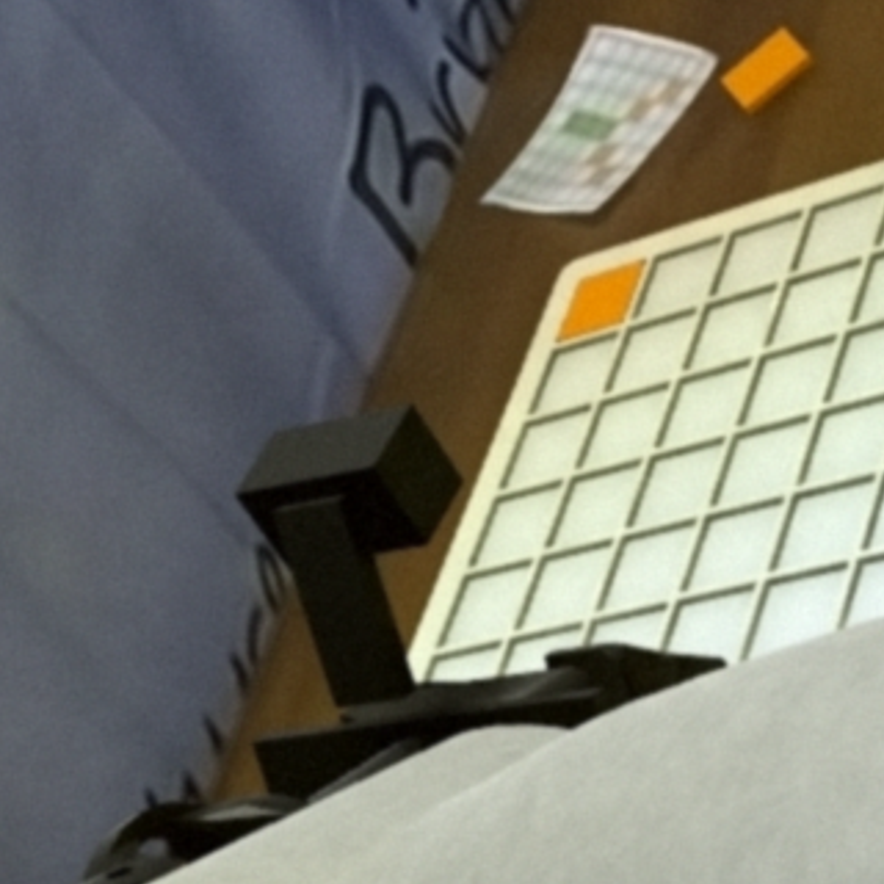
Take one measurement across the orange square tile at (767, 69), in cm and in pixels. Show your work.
Actual span ≈ 2.6 cm
Edges: (734, 97), (798, 44)
Span in the image = sqrt((798 - 734)^2 + (97 - 44)^2) = 83 px
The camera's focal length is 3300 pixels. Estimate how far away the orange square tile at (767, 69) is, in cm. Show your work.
Distance = focal length * actual span / span in the image = 3300 * 2.6 / 83 = 103.4 cm
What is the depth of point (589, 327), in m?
1.003
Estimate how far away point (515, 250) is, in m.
1.077
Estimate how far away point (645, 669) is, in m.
0.782
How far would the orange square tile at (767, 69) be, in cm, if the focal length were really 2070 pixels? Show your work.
Distance = focal length * actual span / span in the image = 2070 * 2.6 / 83 = 64.8 cm
